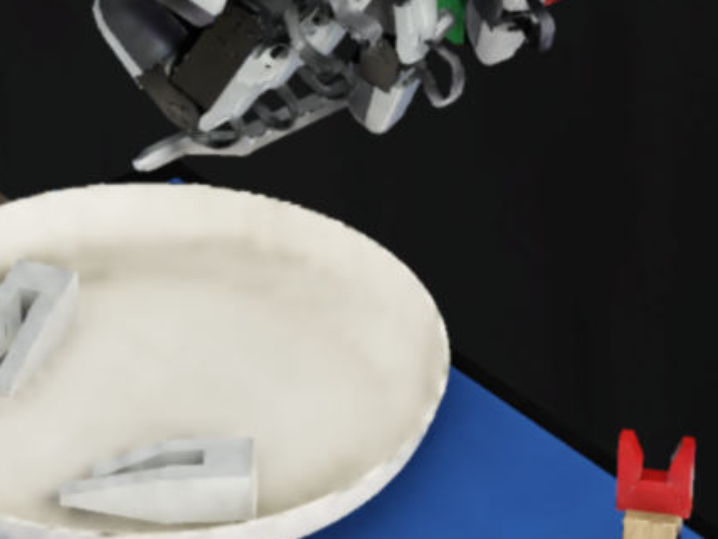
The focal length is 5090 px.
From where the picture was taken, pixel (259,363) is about 5 feet away.
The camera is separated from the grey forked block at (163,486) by 5 feet.
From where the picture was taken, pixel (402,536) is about 5 feet away.
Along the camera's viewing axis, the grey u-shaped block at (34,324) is 5 feet out.
